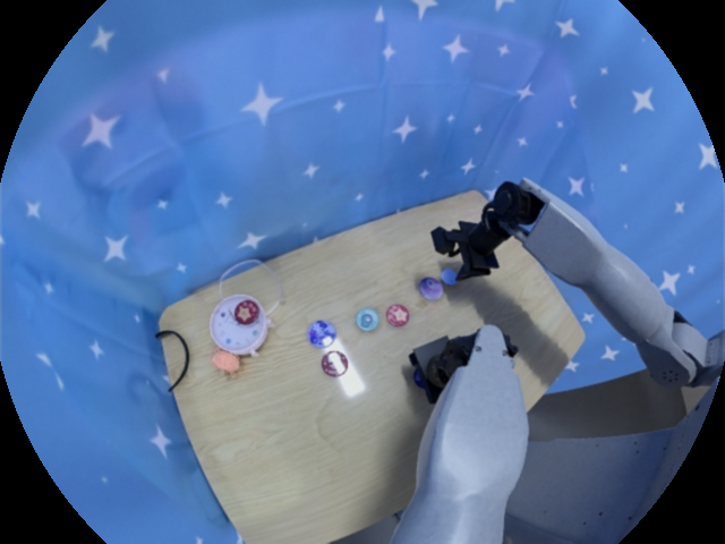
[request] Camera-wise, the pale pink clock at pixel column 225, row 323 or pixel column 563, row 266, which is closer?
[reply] pixel column 563, row 266
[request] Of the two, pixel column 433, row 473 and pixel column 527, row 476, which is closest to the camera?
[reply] pixel column 433, row 473
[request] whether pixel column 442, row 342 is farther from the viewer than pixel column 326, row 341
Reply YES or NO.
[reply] NO
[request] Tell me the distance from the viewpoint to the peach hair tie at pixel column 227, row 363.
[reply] around 42.3 cm
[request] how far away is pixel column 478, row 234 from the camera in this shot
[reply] around 42.6 cm
